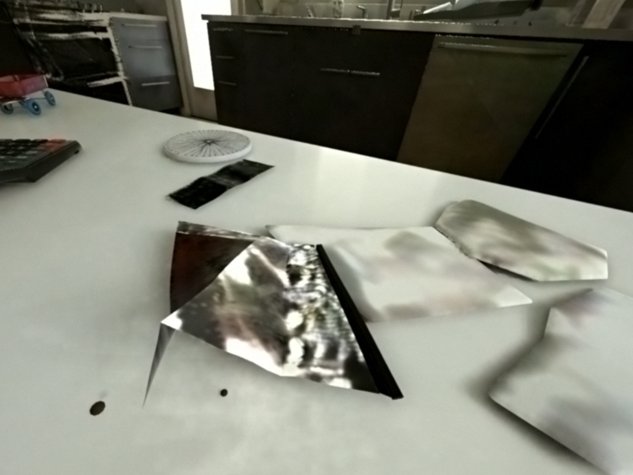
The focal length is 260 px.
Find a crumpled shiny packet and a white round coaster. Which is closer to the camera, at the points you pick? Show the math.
Crumpled shiny packet: at (294, 316), depth ~ 12.1 cm
White round coaster: at (187, 143), depth ~ 31.0 cm
Depths: 12.1 < 31.0
Closer: crumpled shiny packet
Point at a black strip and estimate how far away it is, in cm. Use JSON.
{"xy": [204, 189], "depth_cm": 23.6}
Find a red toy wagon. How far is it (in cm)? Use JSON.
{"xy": [17, 90], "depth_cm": 37.9}
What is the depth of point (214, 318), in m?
0.094
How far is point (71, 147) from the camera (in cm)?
28.2
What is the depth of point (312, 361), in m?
0.096
